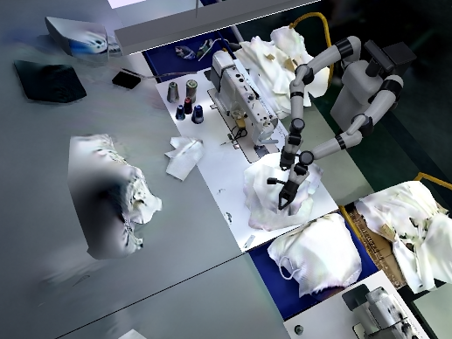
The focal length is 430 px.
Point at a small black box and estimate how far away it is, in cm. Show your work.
Pixel: (124, 79)
Endpoints: (115, 76), (138, 84)
Span in the image = sqrt((138 - 115)**2 + (84 - 76)**2) = 24 px
Actual span ~ 13.4 cm
Depth = focal length * actual span / span in the image = 430 * 13.4 / 24 = 240.1 cm
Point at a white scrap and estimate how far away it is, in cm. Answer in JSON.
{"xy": [192, 153], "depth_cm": 217.1}
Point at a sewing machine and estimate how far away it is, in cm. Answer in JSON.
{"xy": [233, 93], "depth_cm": 219.8}
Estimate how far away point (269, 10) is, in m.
1.09
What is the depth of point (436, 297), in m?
2.17
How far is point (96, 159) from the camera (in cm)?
207.5
